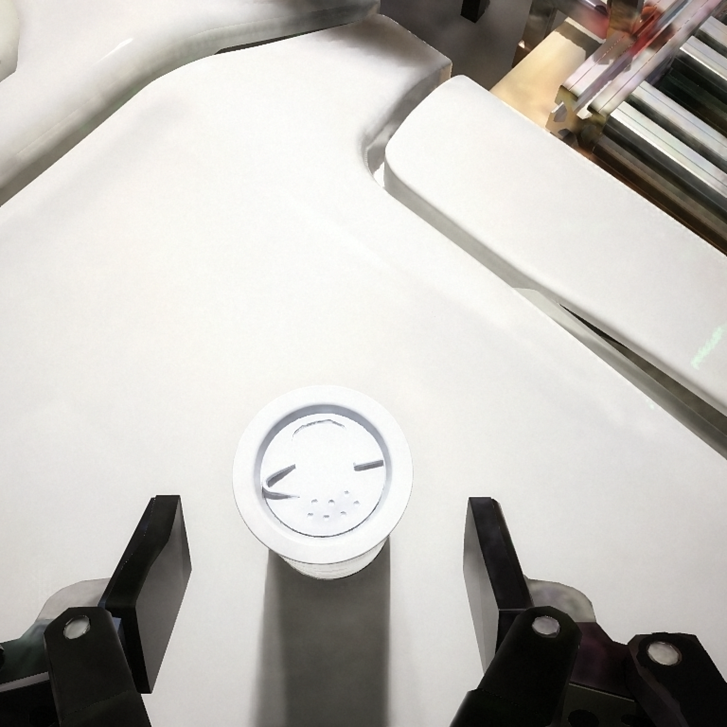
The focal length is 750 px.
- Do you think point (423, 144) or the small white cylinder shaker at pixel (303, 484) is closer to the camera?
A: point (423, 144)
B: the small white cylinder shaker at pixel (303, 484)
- B
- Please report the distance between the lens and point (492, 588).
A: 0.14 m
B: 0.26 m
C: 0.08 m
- A
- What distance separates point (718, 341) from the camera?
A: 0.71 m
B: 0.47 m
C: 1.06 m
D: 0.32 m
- D
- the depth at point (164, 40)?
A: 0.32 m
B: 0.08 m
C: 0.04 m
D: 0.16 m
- A
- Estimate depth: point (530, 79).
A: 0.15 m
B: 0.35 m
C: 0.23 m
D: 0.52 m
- D
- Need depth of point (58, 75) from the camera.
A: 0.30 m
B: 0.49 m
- A
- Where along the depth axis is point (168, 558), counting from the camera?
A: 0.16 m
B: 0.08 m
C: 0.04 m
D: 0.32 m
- A
